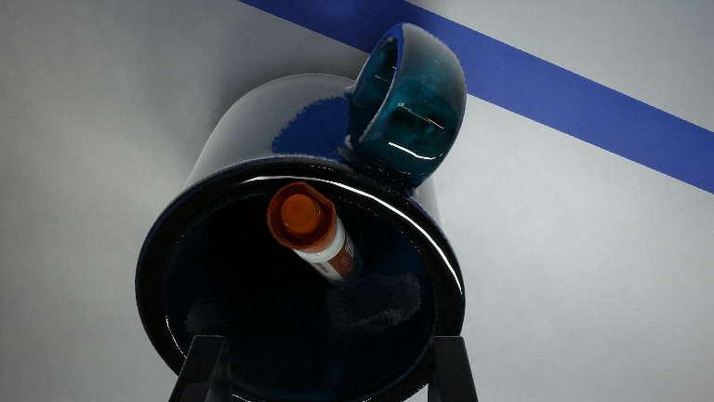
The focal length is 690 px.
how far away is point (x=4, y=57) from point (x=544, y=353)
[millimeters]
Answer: 279 mm.
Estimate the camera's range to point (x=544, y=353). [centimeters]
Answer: 34.6 cm.
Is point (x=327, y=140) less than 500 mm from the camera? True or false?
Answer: True.
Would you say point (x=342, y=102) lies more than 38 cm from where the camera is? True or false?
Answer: False.
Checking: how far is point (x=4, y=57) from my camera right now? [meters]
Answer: 0.276 m.
